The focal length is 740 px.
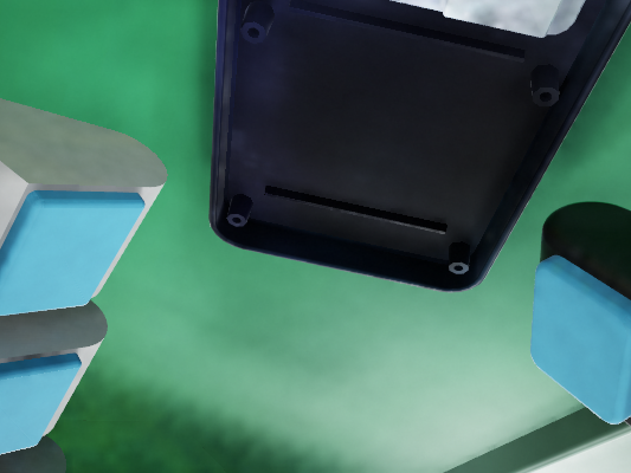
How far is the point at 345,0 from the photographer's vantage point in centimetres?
10.4

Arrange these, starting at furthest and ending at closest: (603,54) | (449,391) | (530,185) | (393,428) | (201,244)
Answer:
(393,428) → (449,391) → (201,244) → (530,185) → (603,54)

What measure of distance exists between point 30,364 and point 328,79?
0.064 m

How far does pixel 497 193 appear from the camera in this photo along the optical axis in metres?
0.129

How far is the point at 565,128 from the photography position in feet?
0.350

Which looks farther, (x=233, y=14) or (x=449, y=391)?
(x=449, y=391)

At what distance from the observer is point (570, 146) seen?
12.1 centimetres

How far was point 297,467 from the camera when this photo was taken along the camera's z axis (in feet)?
0.808

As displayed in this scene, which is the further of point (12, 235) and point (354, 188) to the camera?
point (354, 188)

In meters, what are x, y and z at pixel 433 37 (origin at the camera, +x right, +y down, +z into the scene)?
(0.017, -0.028, 0.104)

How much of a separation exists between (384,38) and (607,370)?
0.057 meters

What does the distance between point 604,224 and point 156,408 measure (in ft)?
0.520

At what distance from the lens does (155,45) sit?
11.9cm

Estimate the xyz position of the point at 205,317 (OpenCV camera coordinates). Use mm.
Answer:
(-27, 20, 181)

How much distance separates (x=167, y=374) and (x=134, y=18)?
4.68 inches

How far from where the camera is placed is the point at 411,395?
0.641ft

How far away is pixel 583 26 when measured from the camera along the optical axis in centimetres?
10.1

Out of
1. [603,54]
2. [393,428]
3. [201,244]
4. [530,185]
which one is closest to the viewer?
[603,54]

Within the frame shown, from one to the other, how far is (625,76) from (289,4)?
0.050m

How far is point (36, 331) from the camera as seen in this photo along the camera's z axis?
0.392 feet

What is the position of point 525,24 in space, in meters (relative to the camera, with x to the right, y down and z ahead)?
(0.028, -0.028, 0.097)

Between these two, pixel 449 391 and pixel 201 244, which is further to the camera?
pixel 449 391

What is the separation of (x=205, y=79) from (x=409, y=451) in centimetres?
14.2
